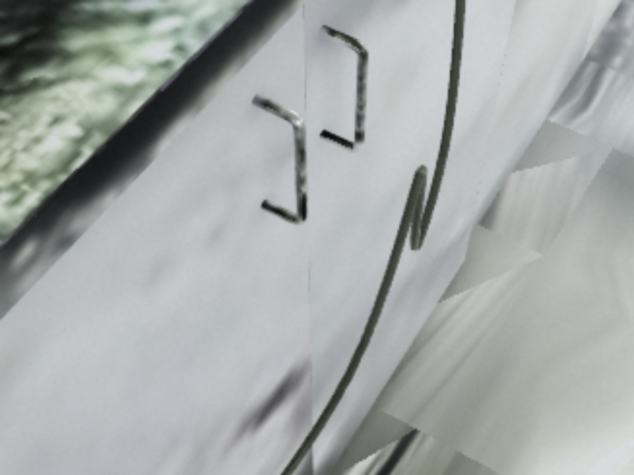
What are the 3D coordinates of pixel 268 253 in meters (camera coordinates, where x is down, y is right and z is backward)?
(0.011, -0.035, -0.731)

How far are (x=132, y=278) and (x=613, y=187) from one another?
44.62 inches

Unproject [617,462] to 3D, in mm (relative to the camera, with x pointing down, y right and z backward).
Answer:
(293, 390, -1269)

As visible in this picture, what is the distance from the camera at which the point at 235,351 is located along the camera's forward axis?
762mm

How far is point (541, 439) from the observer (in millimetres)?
1290

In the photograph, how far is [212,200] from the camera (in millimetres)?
609

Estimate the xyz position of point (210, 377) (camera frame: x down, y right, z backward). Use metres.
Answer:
(0.102, -0.077, -0.738)

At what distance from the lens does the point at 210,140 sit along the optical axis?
1.874 feet

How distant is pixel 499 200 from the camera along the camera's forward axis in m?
1.52

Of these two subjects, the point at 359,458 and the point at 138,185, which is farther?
the point at 359,458

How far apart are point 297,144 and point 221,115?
0.06 meters

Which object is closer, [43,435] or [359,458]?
[43,435]

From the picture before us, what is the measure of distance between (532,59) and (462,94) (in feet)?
0.91

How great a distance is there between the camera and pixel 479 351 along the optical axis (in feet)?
4.48

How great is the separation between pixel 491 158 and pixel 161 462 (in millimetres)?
712

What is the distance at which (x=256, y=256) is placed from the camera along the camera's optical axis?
71.4 centimetres

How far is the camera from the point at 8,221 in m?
0.43

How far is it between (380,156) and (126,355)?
0.34m

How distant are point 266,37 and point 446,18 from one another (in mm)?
355

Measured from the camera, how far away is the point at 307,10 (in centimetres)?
60.6
